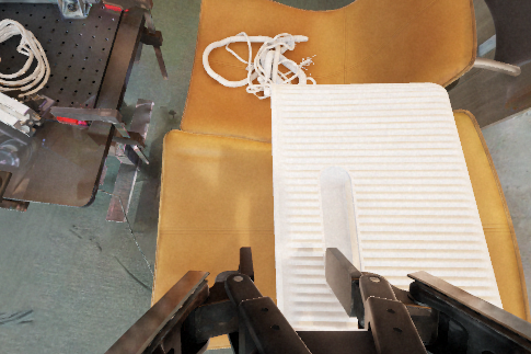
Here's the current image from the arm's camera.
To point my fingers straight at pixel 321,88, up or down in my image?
Up
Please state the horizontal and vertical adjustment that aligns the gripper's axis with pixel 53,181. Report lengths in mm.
357 millimetres left and 15 millimetres up
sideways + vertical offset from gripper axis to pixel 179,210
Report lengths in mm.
173 millimetres left and 66 millimetres down
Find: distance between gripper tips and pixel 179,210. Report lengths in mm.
Approx. 421 millimetres
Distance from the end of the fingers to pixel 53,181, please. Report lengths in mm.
Approx. 444 millimetres
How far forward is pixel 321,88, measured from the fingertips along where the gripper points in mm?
Approx. 87 millimetres
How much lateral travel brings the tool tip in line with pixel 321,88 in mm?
43 millimetres right
